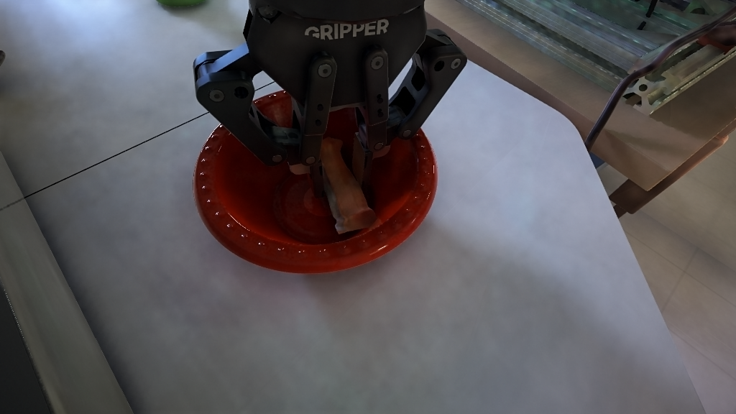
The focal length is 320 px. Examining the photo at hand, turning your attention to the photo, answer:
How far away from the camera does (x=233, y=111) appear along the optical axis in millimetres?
146

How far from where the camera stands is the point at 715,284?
101.3 cm

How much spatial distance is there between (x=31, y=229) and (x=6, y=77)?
23.3 cm

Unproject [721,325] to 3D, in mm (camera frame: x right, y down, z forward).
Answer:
(1032, 346, 941)

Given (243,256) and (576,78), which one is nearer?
(243,256)

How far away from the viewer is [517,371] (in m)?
0.183

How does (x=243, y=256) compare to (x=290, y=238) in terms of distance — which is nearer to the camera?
(x=243, y=256)

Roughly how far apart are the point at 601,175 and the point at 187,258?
1466 mm

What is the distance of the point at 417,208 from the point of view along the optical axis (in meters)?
0.181

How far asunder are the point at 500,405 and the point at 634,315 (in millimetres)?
109

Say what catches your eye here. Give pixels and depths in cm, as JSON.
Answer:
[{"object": "small orange packet", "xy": [346, 193], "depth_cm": 22.9}]

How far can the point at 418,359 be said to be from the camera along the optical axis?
184 millimetres

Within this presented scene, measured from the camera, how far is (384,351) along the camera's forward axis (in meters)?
0.186

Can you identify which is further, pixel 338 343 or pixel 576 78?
pixel 576 78

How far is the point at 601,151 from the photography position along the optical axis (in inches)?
11.65

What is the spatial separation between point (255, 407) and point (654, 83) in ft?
1.285

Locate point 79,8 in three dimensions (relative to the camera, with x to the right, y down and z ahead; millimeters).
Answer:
(-337, -231, 376)

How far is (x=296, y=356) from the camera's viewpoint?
182 mm
